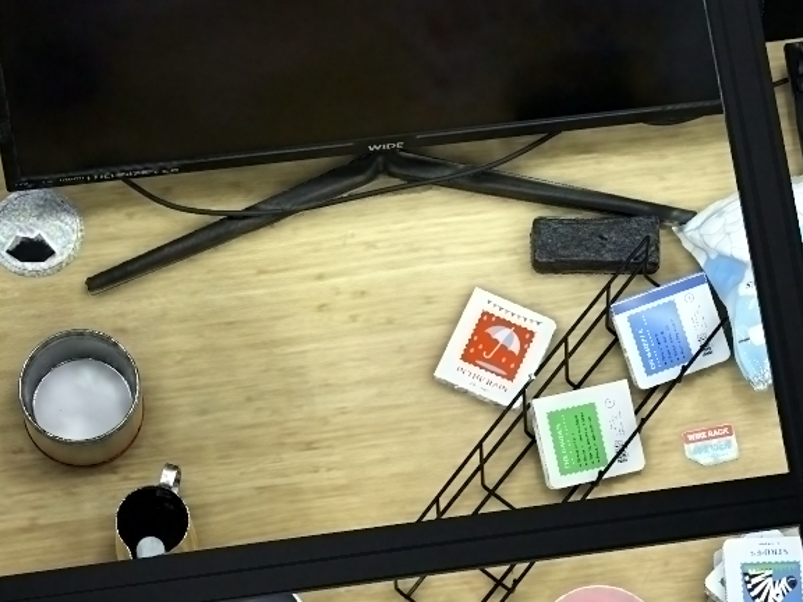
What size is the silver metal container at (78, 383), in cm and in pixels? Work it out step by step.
Actual size: about 13.5 cm
Edge pixels: (67, 330), (95, 467)
Apparent size = sqrt((95 - 67)^2 + (467 - 330)^2) = 140 px
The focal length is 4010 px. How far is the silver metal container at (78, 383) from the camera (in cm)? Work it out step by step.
Depth = focal length * actual size / apparent size = 4010 * 13.5 / 140 = 386.7 cm
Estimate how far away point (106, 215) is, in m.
3.933
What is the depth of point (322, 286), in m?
3.914
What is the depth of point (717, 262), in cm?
390.1
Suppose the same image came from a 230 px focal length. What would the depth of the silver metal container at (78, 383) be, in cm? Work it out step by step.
Depth = focal length * actual size / apparent size = 230 * 13.5 / 140 = 22.2 cm
